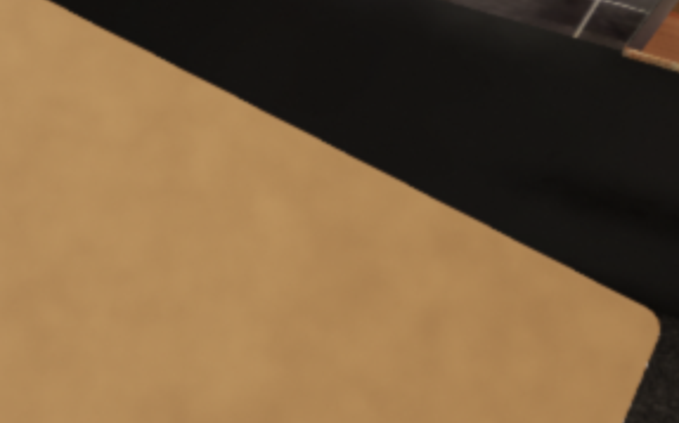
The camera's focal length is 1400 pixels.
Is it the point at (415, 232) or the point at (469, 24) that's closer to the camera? the point at (415, 232)
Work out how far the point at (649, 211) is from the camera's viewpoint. around 127.4cm
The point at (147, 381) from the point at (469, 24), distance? around 46.5cm
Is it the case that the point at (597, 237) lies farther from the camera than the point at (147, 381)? yes
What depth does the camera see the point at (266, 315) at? around 70.7cm
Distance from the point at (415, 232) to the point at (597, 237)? around 65.8cm
